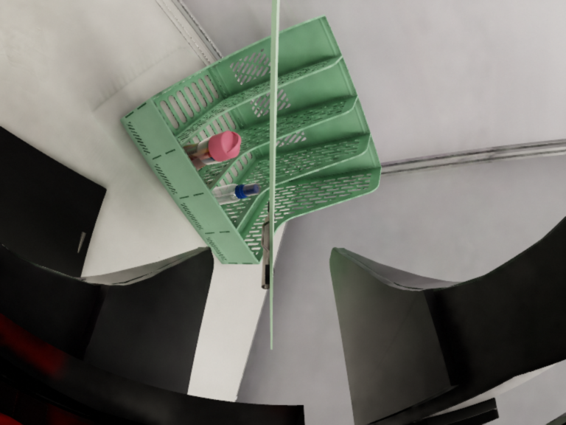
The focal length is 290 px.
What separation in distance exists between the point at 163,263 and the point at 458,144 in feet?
2.534

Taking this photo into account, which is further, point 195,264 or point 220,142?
point 220,142

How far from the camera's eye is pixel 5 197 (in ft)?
0.760

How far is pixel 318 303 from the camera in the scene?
65.8cm

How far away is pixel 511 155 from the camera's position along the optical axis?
0.576m

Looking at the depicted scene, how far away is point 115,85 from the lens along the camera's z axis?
0.380 meters

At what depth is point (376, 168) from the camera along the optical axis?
57.8 cm

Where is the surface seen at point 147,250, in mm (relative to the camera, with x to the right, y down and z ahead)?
(-210, 59, 416)

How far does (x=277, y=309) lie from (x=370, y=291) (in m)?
0.666

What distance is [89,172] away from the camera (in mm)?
343

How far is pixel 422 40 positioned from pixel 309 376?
739 mm

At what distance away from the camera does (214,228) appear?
18.92 inches

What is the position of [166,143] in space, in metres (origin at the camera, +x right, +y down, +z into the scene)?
(-0.166, -0.098, 0.386)

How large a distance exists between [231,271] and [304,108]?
357 mm

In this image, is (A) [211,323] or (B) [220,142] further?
(A) [211,323]

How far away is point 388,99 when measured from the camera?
613mm
